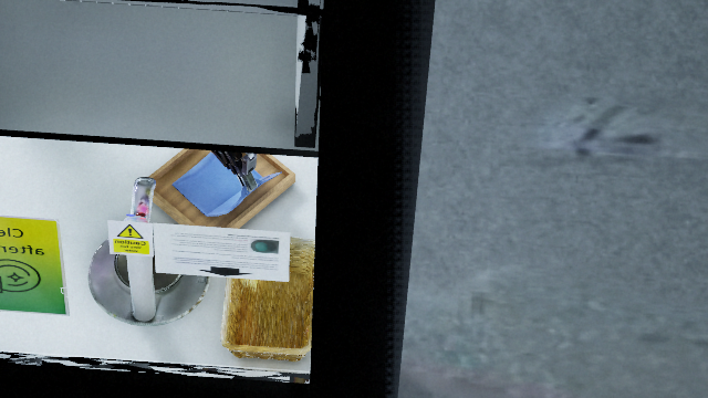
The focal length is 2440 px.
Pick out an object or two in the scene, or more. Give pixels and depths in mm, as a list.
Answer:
- wooden tray wall (173, 211): 4494 mm
- blue folded cloth (216, 195): 4531 mm

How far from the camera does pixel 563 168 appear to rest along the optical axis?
5729mm

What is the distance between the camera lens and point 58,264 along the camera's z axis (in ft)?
13.439

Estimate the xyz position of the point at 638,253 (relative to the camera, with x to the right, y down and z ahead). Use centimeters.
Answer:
(65.4, 12.6, 559.8)

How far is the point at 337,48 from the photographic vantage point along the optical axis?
11.208ft

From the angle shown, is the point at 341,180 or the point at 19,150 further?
the point at 19,150

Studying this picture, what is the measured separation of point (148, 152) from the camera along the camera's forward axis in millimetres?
4606

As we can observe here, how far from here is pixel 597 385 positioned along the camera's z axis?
539.2 centimetres

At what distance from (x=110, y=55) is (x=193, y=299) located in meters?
0.679

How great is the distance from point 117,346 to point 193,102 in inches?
27.15

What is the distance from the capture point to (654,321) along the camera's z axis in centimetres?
549.3

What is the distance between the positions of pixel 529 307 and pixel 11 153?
1.421 m

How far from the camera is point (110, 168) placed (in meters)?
4.581

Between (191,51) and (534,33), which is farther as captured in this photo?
(534,33)

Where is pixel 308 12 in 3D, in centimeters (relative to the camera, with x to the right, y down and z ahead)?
(-6.6, -26.9, 351.4)

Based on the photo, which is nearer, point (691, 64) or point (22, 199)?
point (22, 199)

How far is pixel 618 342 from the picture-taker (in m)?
5.458

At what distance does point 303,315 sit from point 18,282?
1.796 ft
